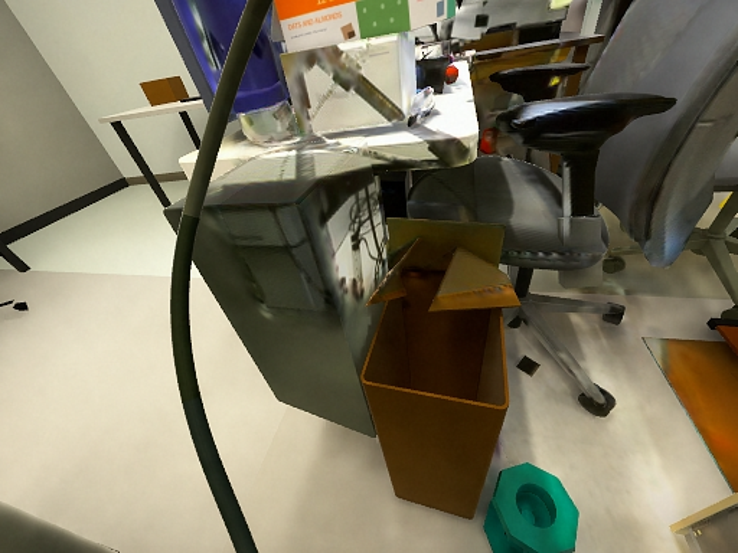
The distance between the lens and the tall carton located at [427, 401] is 37.5 centimetres.
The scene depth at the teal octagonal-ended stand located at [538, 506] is 55.3 centimetres.
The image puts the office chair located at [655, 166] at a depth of 52.1 centimetres.
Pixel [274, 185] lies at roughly 31.8 centimetres from the camera.
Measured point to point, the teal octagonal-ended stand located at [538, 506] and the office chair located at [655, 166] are 66.3 centimetres apart.
